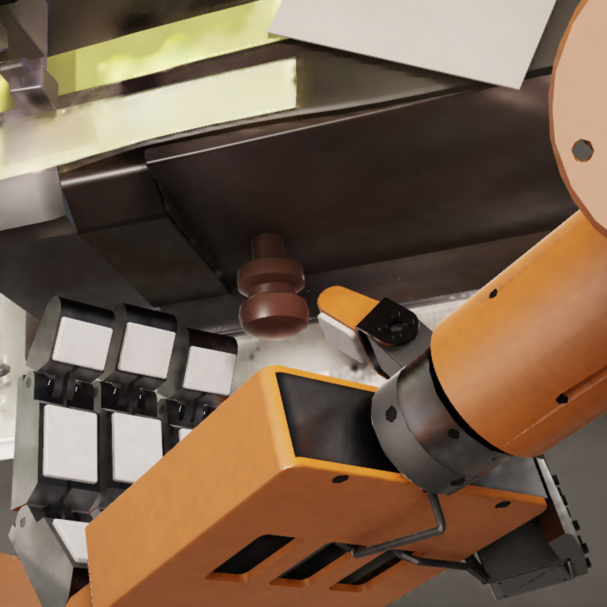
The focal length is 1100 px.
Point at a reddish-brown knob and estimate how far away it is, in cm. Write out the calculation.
Position in the image: (267, 275)
Endpoints: (271, 232), (274, 340)
Span in pixels = √((274 - 271)² + (340 - 232)²) = 108 px
Actual span ≈ 5.2 cm
Distance from the camera = focal length · actual span / span in pixels = 1100 · 5.2 / 108 = 53.0 cm
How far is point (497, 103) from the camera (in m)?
0.448
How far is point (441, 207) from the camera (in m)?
0.518
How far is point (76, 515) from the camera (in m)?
0.484
